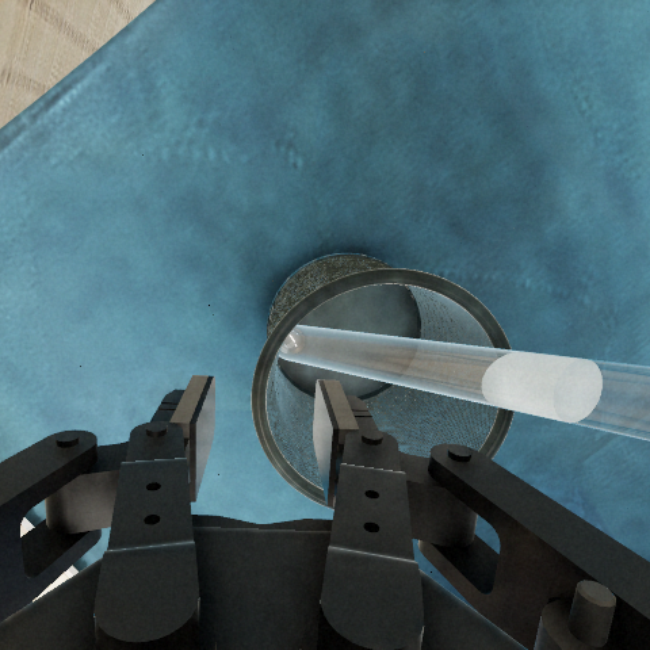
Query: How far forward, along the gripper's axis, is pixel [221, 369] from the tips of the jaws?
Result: 11.2 centimeters
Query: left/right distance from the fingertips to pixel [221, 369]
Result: Left 2.5 centimeters
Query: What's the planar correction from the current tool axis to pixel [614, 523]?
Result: Right 20.6 centimeters, down 12.3 centimeters
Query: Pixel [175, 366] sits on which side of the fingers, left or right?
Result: Left
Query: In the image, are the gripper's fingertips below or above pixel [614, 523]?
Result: Above
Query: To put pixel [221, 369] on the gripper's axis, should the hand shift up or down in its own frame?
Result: Down
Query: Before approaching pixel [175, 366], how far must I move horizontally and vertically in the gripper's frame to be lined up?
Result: Left 5.0 centimeters, down 2.4 centimeters
